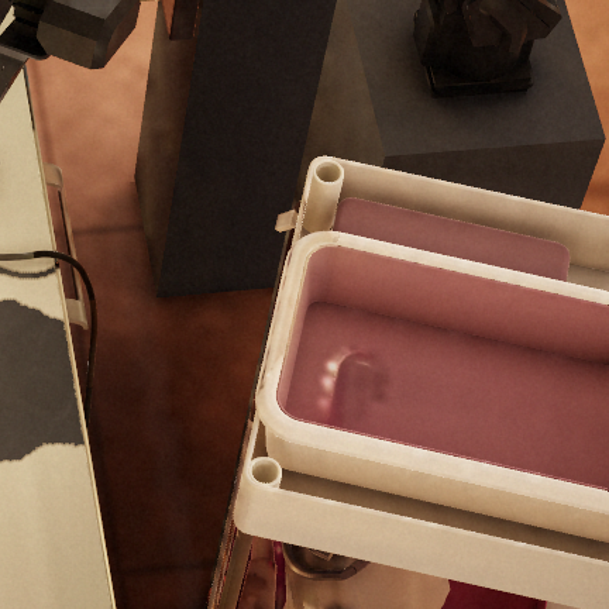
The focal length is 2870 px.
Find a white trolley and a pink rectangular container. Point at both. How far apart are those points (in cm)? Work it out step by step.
White trolley: at (523, 566), depth ≈ 152.7 cm
Pink rectangular container: at (519, 443), depth ≈ 159.4 cm
Offset across the image ≈ 6.3 cm
Depth offset = 159.4 - 152.7 = 6.7 cm
Total distance = √(offset across the image² + depth offset²) = √(6.3² + 6.7²) = 9.2 cm
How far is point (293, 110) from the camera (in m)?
2.460
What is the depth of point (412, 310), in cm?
162.7
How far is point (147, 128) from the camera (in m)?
2.654
